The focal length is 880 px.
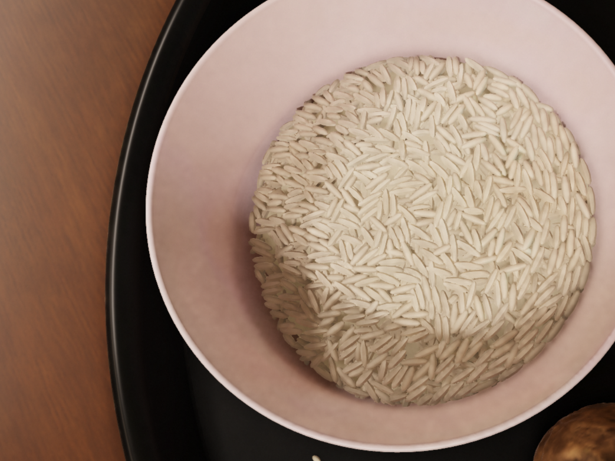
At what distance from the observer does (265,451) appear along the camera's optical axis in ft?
0.792

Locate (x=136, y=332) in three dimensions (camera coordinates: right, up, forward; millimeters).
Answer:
(-46, -27, 236)

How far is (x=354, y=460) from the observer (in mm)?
237

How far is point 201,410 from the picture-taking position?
0.247 m

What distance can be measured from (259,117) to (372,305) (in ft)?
0.205

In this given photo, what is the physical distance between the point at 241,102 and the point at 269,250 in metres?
0.042

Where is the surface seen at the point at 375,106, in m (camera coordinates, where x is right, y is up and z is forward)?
(0.019, 0.035, 0.245)

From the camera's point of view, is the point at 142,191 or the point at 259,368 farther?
the point at 142,191

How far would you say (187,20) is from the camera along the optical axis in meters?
0.256

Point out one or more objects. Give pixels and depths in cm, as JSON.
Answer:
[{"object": "pinkish white bowl", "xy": [210, 319], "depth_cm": 22.0}, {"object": "rice", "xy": [381, 193], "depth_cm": 23.4}]

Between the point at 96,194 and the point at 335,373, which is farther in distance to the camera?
the point at 96,194

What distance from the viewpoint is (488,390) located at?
8.81 inches

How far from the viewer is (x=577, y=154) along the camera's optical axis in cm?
22.7

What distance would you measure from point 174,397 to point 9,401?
0.181 ft

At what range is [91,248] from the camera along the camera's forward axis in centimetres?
26.8

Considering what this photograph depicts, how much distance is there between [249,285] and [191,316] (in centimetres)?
4.0

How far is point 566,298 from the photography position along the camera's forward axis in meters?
0.222
